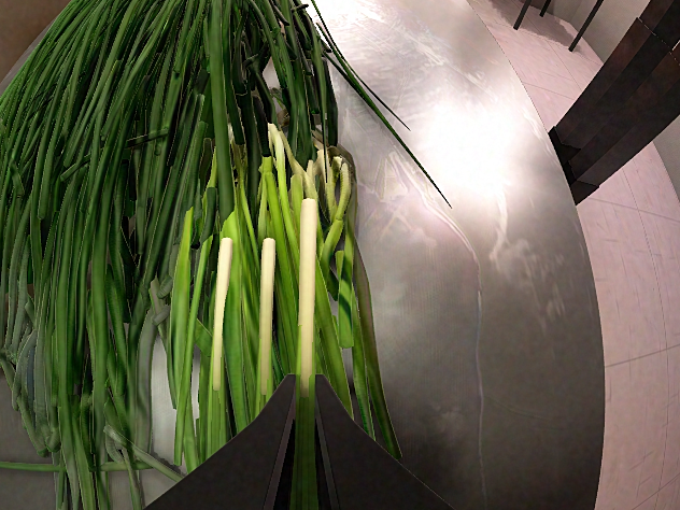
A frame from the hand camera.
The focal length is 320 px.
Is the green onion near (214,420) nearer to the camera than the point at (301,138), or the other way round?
green onion near (214,420)

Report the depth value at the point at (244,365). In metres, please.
0.145

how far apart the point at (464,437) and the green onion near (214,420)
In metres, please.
0.137

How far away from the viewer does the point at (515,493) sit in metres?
0.140

